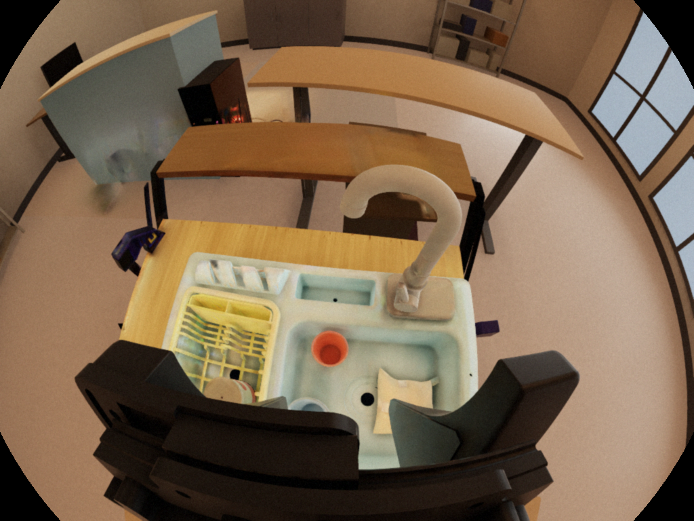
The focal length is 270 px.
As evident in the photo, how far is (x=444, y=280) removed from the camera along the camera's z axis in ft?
1.055

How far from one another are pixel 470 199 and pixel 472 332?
238mm

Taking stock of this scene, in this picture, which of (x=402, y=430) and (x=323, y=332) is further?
(x=323, y=332)

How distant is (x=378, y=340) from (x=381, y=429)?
117 millimetres

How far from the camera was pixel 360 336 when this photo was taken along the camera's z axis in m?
0.332

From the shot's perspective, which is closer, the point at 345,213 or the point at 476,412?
the point at 476,412

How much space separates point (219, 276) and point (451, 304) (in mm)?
285

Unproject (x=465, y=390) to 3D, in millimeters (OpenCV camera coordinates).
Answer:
(137, 151, 264)

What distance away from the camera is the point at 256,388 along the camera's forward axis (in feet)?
0.972

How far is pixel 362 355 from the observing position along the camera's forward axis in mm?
337

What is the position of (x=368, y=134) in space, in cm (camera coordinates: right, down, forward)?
(4.1, -24.1, 47.3)

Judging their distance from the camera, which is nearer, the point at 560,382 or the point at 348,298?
the point at 560,382

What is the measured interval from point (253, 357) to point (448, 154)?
18.98 inches

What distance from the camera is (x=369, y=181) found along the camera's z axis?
0.562ft

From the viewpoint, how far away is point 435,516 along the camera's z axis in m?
0.022

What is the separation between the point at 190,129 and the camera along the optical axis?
1.572 ft

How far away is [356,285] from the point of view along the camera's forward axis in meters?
0.343
